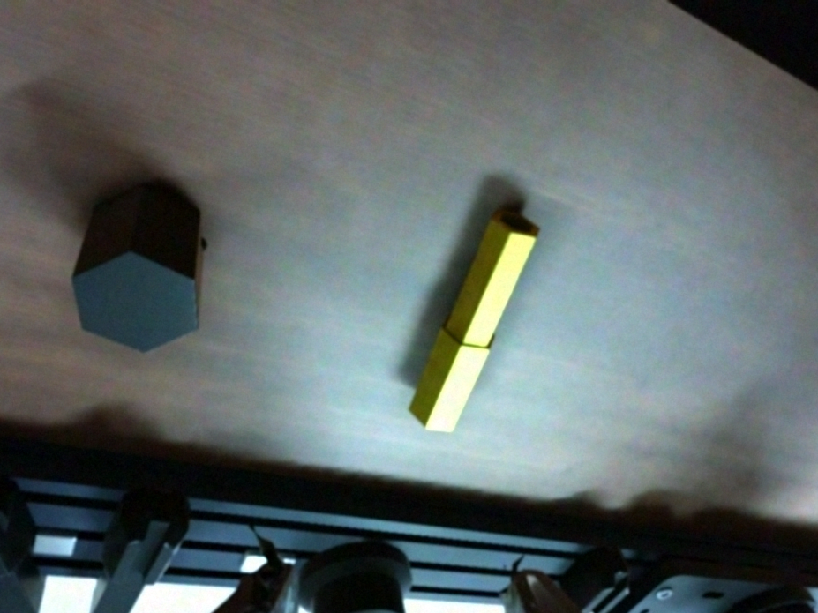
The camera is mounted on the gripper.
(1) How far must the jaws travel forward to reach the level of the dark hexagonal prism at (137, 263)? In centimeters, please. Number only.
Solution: 9.4
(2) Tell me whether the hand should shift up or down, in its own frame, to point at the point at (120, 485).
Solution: down
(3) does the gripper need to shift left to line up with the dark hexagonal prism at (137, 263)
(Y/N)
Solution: Y
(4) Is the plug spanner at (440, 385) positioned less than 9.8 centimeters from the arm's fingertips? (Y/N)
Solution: N
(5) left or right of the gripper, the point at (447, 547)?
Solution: right
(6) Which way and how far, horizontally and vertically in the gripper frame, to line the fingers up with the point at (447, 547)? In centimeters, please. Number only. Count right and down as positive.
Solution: 1.1, 14.6
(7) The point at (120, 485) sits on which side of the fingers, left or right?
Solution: left
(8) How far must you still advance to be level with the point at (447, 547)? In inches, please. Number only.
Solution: 7.3
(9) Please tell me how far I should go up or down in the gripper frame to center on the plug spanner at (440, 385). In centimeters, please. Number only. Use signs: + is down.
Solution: 4.3
